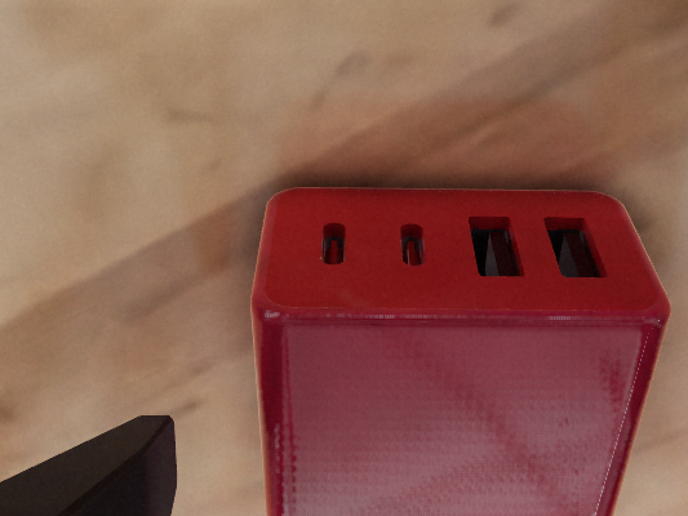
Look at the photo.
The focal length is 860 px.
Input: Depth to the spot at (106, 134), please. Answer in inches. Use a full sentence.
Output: Judging by eye, the spot at (106, 134) is 4.2 inches from the camera.
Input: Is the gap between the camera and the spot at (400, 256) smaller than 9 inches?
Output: Yes
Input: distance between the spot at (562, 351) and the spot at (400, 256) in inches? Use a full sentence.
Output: The spot at (562, 351) and the spot at (400, 256) sit about 0.8 inches from each other.
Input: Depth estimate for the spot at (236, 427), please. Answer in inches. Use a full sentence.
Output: From the viewpoint of this photo, the spot at (236, 427) is 5.4 inches away.
